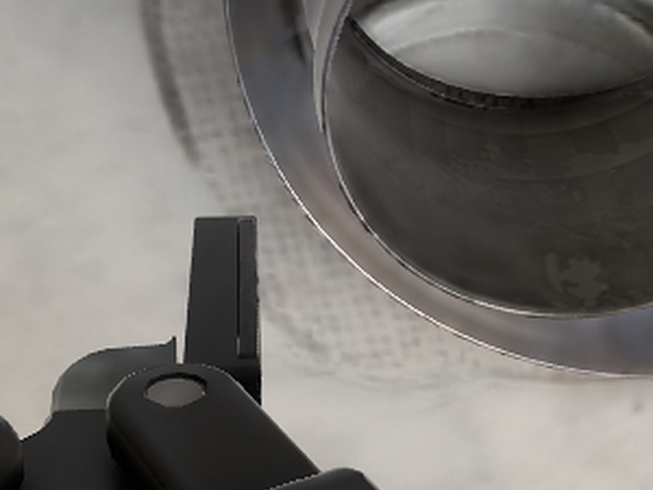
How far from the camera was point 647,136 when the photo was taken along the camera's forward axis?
42.2cm

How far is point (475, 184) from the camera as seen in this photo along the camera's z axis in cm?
41.1

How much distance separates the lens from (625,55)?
428 millimetres

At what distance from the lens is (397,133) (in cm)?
41.6

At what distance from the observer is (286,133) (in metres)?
0.443

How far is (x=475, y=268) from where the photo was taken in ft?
1.209

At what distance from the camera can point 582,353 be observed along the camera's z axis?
1.538 ft

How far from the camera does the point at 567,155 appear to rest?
43.0 cm

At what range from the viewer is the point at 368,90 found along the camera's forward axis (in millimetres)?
424

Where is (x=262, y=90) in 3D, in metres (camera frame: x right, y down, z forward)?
(-0.019, -0.045, 0.435)
